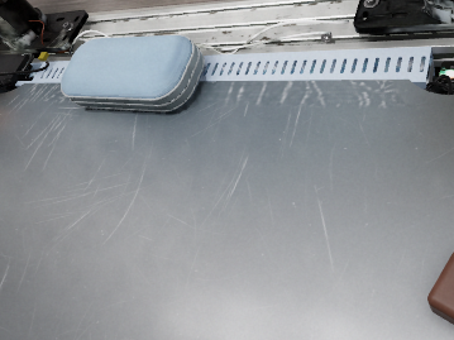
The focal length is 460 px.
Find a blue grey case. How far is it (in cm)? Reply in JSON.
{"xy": [162, 85], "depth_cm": 47.8}
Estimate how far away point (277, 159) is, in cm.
42.7
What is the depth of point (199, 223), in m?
0.422
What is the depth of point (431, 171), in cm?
36.9
